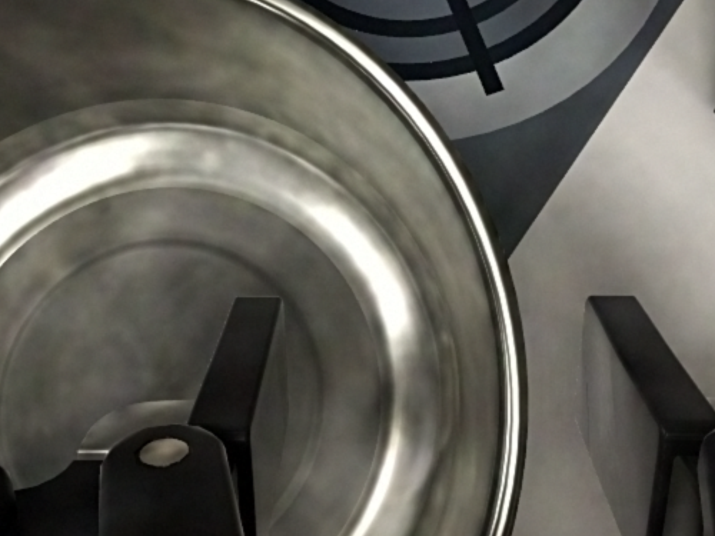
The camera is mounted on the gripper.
**Question:** closer one? the spot at pixel [448, 379] / the spot at pixel [153, 405]
1. the spot at pixel [448, 379] 2. the spot at pixel [153, 405]
**Answer:** 2. the spot at pixel [153, 405]

**Question:** Looking at this photo, what's the depth of the spot at pixel [95, 343]?
1. 8 centimeters 2. 15 centimeters
**Answer:** 2. 15 centimeters

**Question:** Could you check if the spot at pixel [262, 299] is closer to the camera than 23 centimeters?
1. No 2. Yes
**Answer:** 2. Yes

**Question:** what is distance of the spot at pixel [136, 145] to the camera
1. 102 centimeters 2. 55 centimeters 3. 16 centimeters 4. 30 centimeters
**Answer:** 3. 16 centimeters

**Question:** How far from the camera would you say the spot at pixel [53, 378] is?
1. 52 centimeters 2. 15 centimeters 3. 8 centimeters 4. 28 centimeters
**Answer:** 2. 15 centimeters

**Question:** Tell me if the spot at pixel [215, 6] is nearer to the camera than 23 centimeters.
1. Yes 2. No
**Answer:** 1. Yes

